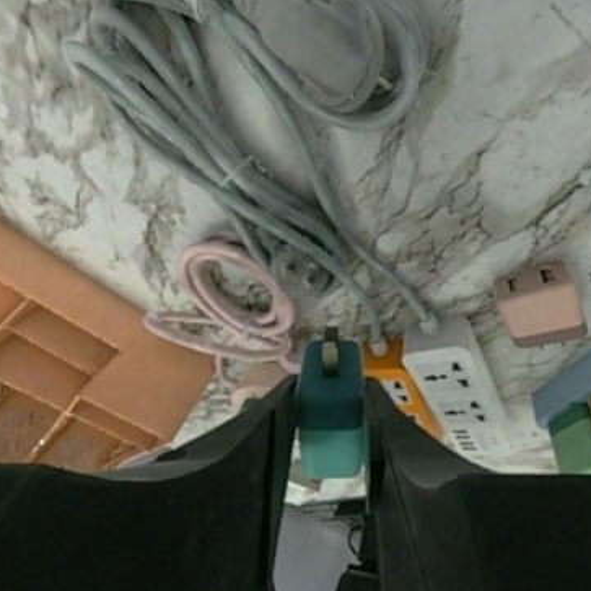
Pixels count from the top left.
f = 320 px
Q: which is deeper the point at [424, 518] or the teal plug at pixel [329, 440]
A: The teal plug at pixel [329, 440]
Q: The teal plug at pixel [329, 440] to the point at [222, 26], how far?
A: 16.7 cm
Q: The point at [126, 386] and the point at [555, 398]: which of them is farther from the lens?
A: The point at [126, 386]
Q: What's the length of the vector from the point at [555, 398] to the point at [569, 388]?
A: 1.4 cm
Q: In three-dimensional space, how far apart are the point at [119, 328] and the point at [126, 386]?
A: 5.5 cm
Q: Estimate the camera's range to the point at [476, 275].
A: 18.6 cm
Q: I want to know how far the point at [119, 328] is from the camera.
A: 33.3 cm
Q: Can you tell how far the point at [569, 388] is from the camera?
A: 19.4 cm
